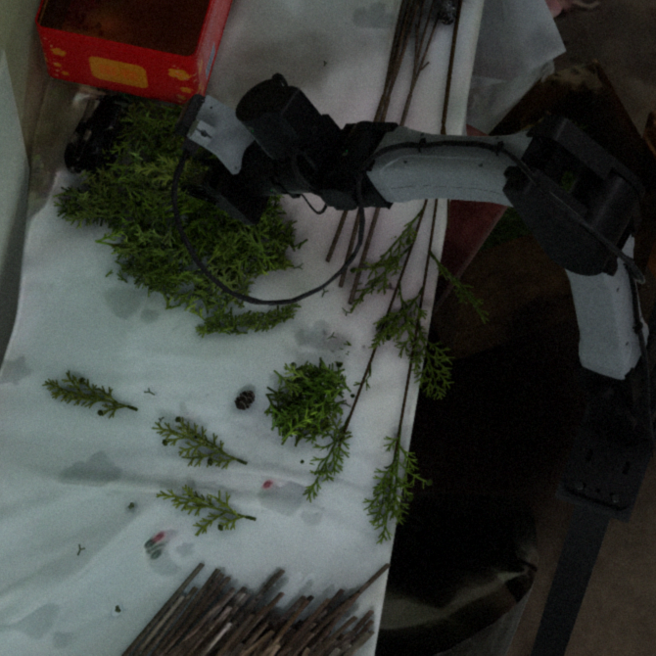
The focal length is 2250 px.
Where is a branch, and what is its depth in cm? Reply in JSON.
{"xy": [382, 333], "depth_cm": 244.1}
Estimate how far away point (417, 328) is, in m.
2.459
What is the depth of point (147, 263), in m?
2.500
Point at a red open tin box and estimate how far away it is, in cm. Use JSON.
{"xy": [149, 3], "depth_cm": 268.3}
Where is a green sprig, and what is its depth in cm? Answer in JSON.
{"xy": [196, 498], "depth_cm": 237.3}
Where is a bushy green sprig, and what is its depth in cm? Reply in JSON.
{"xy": [112, 194], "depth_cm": 255.0}
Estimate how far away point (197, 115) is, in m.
2.302
